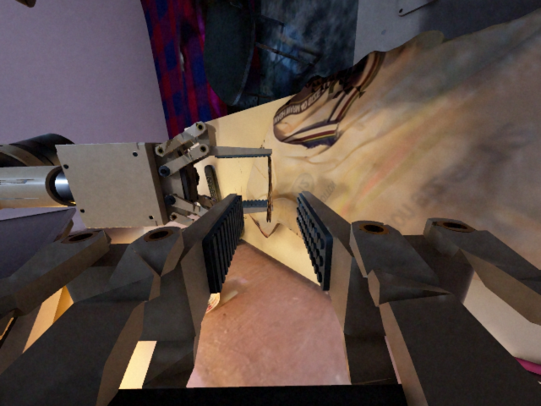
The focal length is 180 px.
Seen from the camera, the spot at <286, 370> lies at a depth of 24.0 centimeters.
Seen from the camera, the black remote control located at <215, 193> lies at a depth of 59.5 centimeters.
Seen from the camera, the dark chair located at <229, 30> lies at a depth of 83.9 centimeters.
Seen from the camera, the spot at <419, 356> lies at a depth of 1.6 centimeters.
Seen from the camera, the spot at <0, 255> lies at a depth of 34.0 centimeters.
